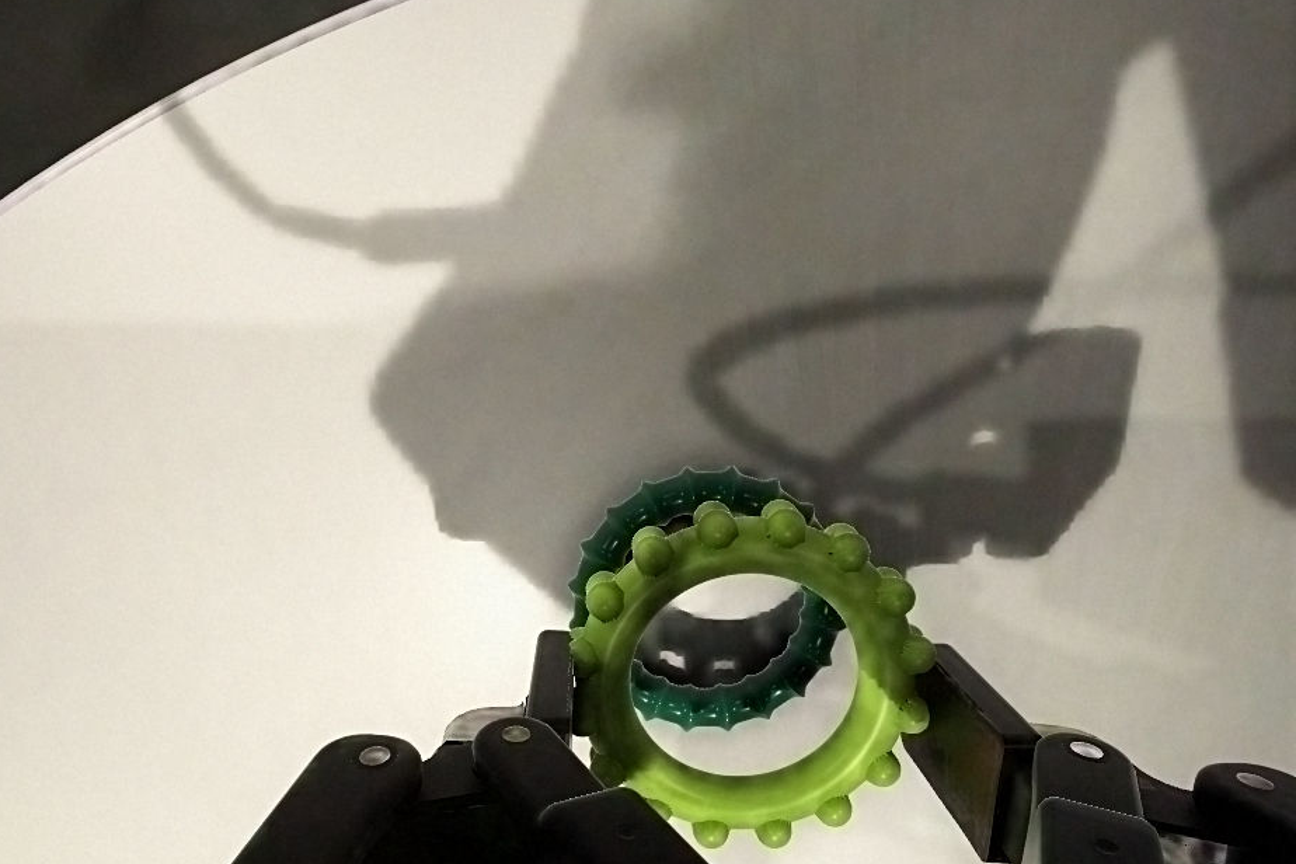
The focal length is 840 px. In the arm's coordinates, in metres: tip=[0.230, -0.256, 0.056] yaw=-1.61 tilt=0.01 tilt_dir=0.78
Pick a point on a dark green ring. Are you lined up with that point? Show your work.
Dark green ring: at (811, 652)
Where the gripper would land: (711, 599)
Offset right in the picture ≈ 0.021 m
Offset up in the picture ≈ -0.007 m
Picture right, in the arm's axes = (cos(yaw), sin(yaw)) = (cos(-1.61), sin(-1.61)) = (-0.039, -0.999)
Picture up, in the arm's axes = (-sin(yaw), cos(yaw)) = (0.999, -0.039)
Move = offset right × picture right + offset up × picture up = 0.021 × (-0.039, -0.999) + (-0.007) × (0.999, -0.039) = (-0.008, -0.021) m
New position = tip + move = (0.230, -0.256) + (-0.008, -0.021) = (0.222, -0.277) m
Distance to move = √((-0.008)² + (-0.021)²) = 0.022 m
Lined up (within 0.02 m)? 0.022 ≥ 0.02, so no
